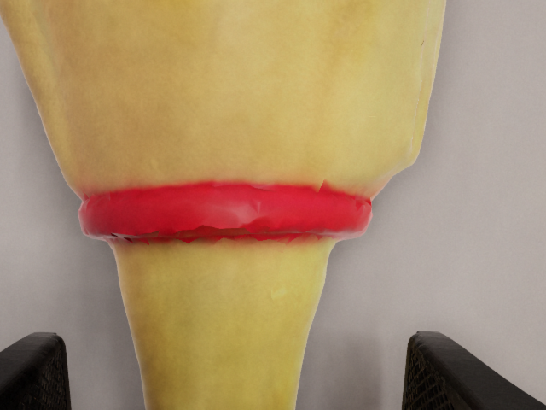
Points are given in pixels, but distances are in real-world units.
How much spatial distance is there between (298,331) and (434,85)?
6.4cm

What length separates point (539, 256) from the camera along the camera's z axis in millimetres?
143

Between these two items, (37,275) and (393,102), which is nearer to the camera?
(393,102)

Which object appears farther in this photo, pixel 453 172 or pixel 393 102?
pixel 453 172

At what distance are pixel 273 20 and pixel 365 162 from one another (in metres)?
0.03

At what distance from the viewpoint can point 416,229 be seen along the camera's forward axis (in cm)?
15.1

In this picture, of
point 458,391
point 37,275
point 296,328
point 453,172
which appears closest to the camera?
point 458,391

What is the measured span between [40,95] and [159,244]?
35 mm

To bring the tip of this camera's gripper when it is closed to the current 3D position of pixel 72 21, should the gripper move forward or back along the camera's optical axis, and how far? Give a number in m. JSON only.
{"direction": "back", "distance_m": 0.018}

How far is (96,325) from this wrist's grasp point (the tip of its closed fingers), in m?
0.06

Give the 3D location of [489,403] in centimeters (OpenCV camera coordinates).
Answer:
(2.8, 2.6, 9.2)

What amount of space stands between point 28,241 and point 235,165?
99 millimetres

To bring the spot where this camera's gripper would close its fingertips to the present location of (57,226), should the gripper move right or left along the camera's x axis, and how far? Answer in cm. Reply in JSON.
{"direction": "left", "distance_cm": 4.9}

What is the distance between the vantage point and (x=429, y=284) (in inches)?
5.88

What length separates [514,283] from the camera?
14.4 cm

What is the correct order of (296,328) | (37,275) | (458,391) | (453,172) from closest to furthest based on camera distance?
(458,391) → (296,328) → (453,172) → (37,275)

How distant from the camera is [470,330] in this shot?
0.15m

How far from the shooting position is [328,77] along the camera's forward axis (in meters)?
0.11

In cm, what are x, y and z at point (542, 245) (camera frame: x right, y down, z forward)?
(5.4, 0.8, 14.3)

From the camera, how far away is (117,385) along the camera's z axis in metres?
0.17

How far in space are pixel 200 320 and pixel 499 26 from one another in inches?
3.49

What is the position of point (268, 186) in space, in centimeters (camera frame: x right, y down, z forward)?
(-0.1, -0.3, 10.8)

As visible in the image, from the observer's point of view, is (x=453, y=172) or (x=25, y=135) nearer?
(x=453, y=172)

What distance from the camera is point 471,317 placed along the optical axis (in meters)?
0.15

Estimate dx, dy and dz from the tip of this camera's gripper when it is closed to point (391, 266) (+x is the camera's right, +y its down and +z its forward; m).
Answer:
(0.032, -0.017, 0.027)

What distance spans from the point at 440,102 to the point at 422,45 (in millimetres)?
36

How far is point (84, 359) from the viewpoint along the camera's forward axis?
177mm
